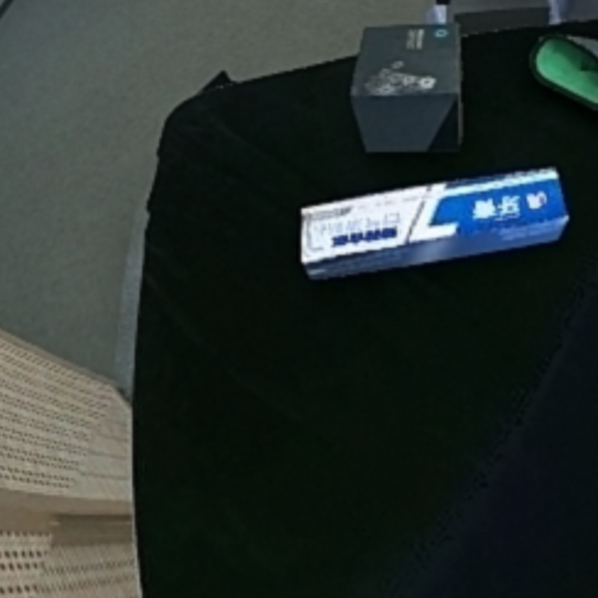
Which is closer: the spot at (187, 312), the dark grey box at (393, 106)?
The dark grey box at (393, 106)
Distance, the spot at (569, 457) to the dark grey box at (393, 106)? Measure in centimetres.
Around 34.5 centimeters
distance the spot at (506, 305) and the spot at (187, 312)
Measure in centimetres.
Around 30.8 centimeters
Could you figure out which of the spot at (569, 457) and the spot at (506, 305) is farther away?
The spot at (506, 305)
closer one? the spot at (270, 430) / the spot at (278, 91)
The spot at (270, 430)
